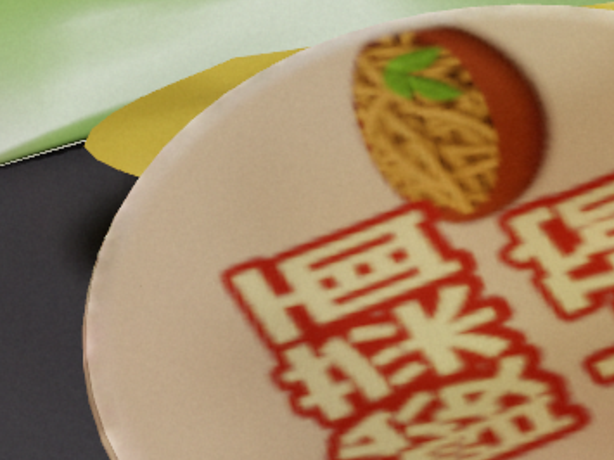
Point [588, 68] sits 57.5 cm from the camera.
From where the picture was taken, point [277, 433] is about 52.0 cm away.
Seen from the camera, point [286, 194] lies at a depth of 55.5 cm.
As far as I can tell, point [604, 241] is 54.8 cm from the camera.
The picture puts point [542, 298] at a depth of 53.9 cm.
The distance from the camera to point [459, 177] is 55.8 cm.
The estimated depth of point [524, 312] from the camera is 53.7 cm.
